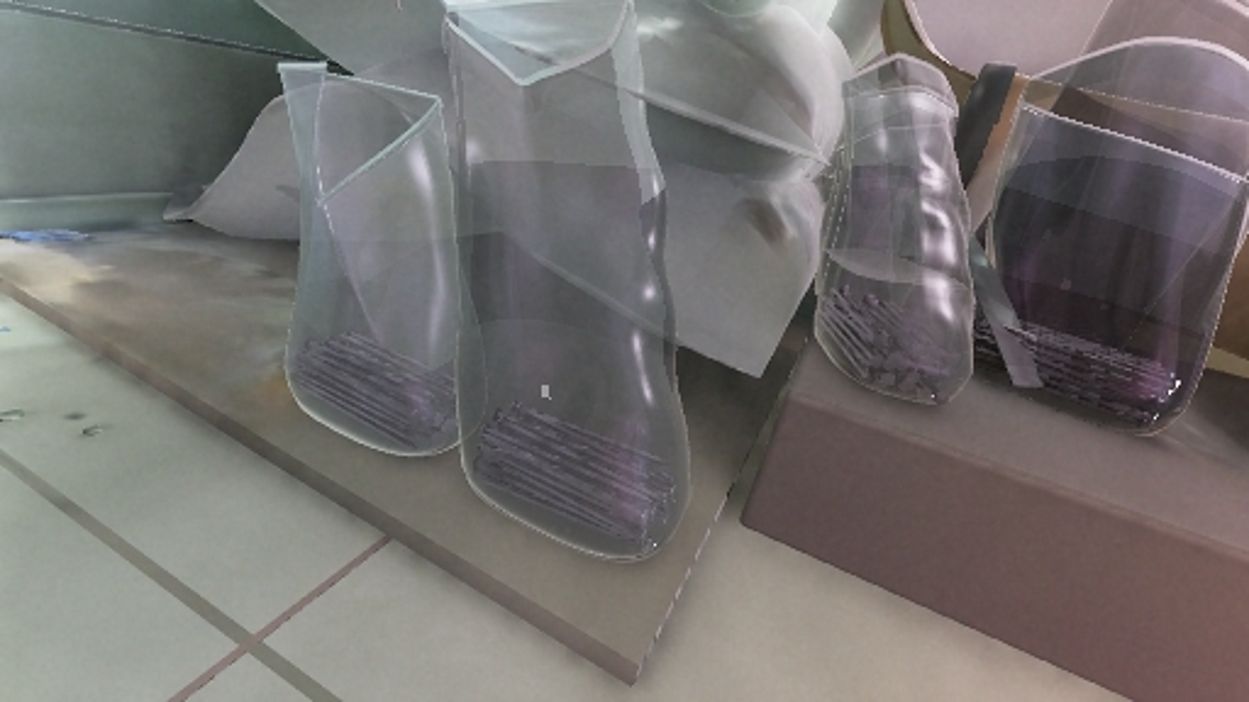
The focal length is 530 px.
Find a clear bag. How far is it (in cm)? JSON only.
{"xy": [352, 240], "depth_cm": 20.2}
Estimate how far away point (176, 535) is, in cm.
18.1
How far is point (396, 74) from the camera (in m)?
0.279
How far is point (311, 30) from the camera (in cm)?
33.4
